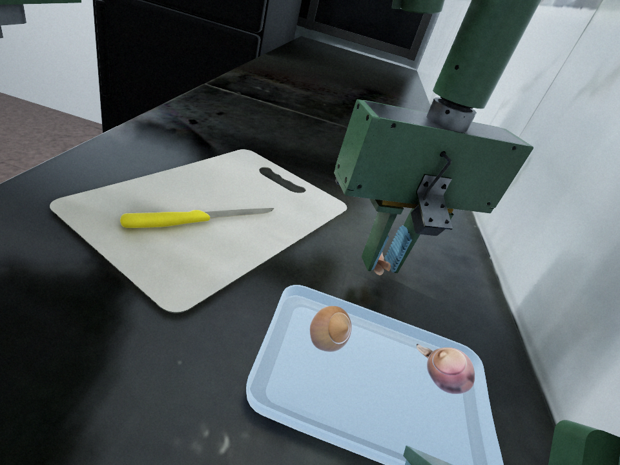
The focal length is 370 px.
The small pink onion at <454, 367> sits 30.0 centimeters from the camera.
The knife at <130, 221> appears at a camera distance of 37.5 centimeters.
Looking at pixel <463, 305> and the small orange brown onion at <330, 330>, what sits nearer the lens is the small orange brown onion at <330, 330>.
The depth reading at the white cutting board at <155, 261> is 35.2 centimeters.
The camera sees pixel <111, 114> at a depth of 145.1 centimeters.
